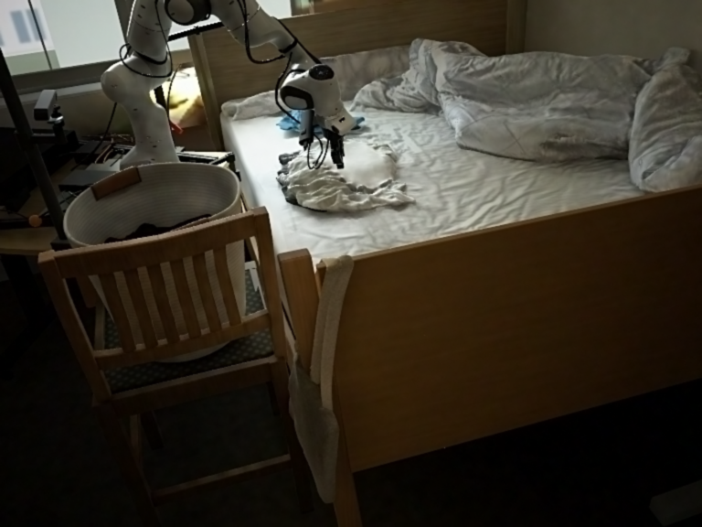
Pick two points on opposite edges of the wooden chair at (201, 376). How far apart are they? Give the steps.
Real size ~ 47.4 cm
Edge pixels: (92, 399), (288, 358)
Size in the image = sqrt((288 - 92)**2 + (399 - 358)**2) = 200 px
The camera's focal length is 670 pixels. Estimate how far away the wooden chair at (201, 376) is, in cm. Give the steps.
Distance from the camera = focal length * real size / size in the image = 670 * 47.4 / 200 = 158.8 cm
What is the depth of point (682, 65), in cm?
230.2
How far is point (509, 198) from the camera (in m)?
2.187
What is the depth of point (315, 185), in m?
2.225
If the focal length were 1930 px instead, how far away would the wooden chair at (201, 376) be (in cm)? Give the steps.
Distance from the camera = focal length * real size / size in the image = 1930 * 47.4 / 200 = 457.4 cm
